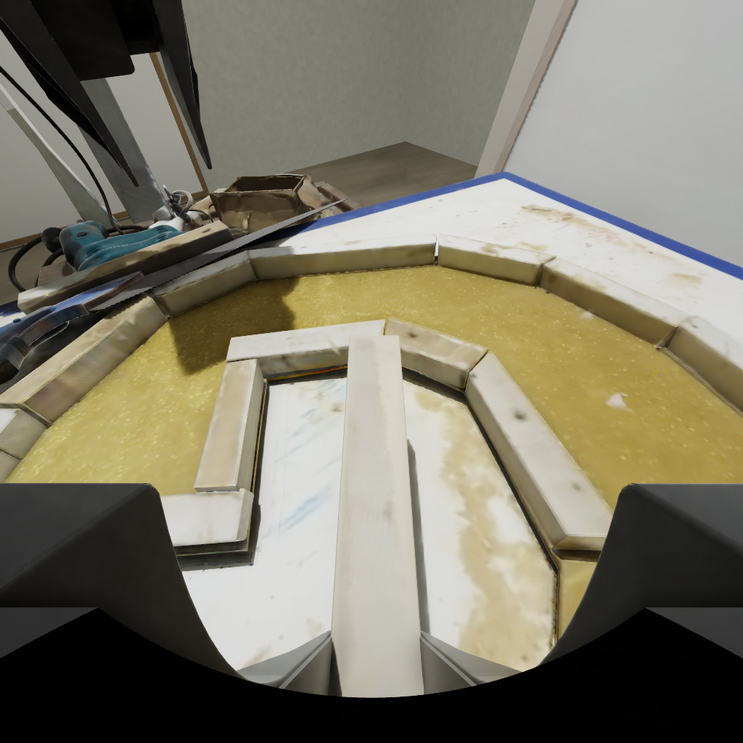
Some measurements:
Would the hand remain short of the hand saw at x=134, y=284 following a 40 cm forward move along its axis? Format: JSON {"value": false}
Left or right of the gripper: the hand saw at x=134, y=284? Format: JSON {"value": "left"}
